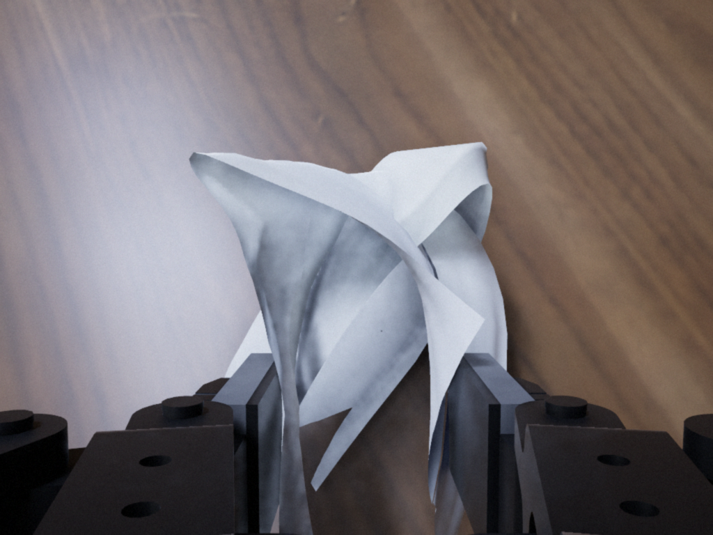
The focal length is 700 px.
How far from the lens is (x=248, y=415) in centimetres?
9.2

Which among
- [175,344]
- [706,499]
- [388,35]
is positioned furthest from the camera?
[388,35]

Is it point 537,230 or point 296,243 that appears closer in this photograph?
point 296,243

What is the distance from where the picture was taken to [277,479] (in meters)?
0.111

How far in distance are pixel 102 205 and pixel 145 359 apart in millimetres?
48

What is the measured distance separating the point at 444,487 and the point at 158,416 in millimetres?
63

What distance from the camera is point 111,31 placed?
0.223m

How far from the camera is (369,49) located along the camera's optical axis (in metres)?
0.219

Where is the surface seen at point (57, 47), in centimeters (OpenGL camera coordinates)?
(-9.5, 7.0, -22.0)

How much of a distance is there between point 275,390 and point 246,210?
29 millimetres

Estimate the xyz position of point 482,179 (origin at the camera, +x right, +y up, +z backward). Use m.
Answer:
(0.026, 0.018, -0.143)

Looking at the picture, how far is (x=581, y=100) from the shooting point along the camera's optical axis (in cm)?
21.1

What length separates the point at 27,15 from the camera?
8.87 inches

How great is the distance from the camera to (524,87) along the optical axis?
213mm

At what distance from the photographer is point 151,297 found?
18.7 centimetres

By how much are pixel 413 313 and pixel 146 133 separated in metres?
0.098

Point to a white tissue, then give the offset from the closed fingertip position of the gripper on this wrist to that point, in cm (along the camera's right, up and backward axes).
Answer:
(338,302), offset (-0.6, 2.0, -1.1)

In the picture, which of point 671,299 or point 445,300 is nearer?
point 445,300
